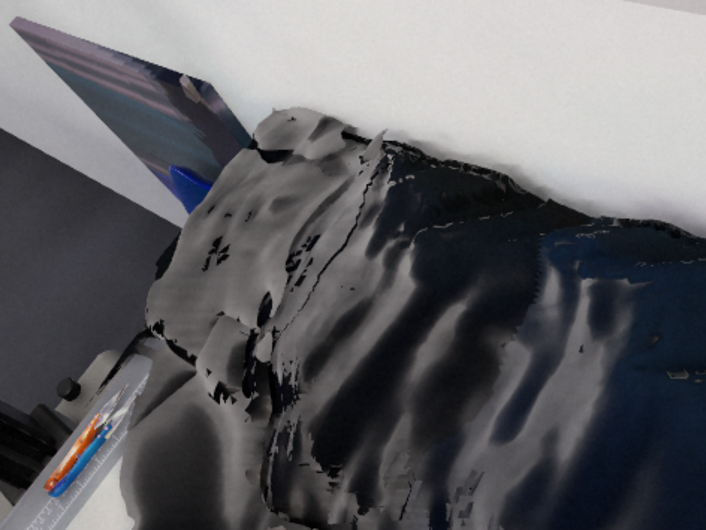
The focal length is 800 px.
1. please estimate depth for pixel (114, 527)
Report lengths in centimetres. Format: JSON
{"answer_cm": 68.5}
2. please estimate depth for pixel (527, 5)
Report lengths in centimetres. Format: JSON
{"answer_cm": 47.0}
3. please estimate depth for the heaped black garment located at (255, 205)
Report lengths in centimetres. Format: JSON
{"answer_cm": 74.8}
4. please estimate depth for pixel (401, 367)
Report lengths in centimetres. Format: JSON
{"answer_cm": 56.2}
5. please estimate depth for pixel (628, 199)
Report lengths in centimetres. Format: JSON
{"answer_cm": 58.0}
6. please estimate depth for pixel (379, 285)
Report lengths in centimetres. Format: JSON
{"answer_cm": 59.3}
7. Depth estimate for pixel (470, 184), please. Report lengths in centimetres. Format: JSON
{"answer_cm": 61.6}
